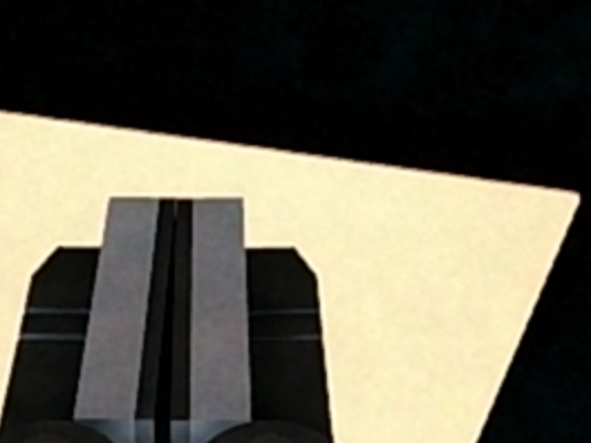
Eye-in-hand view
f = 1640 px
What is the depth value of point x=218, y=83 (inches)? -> 12.0 inches
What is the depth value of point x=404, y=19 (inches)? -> 11.3 inches
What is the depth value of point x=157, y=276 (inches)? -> 5.9 inches
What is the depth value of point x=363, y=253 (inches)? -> 12.7 inches
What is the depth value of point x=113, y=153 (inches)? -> 12.1 inches
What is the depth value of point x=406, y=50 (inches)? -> 11.5 inches
